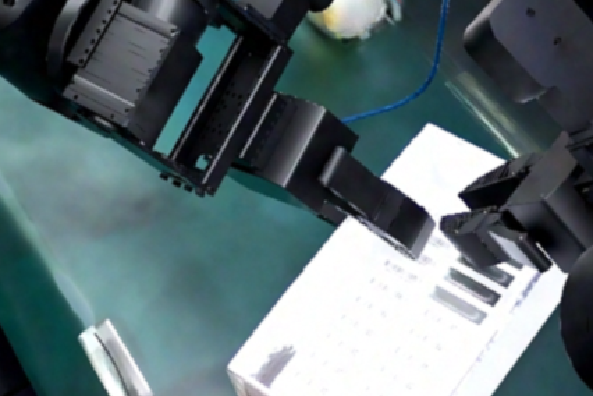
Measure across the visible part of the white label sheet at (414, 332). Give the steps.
Physical size ≈ 8.6 cm
Edge pixels: (353, 287), (455, 363)
Apparent size = √((455 - 353)² + (363 - 287)²) = 127 px
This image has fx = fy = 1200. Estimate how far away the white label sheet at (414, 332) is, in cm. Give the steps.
Depth = focal length × physical size / apparent size = 1200 × 8.6 / 127 = 81.3 cm
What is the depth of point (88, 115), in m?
0.64
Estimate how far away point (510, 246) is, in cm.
67.3
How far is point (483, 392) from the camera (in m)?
0.77
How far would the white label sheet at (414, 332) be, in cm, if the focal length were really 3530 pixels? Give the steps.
Depth = focal length × physical size / apparent size = 3530 × 8.6 / 127 = 239.0 cm
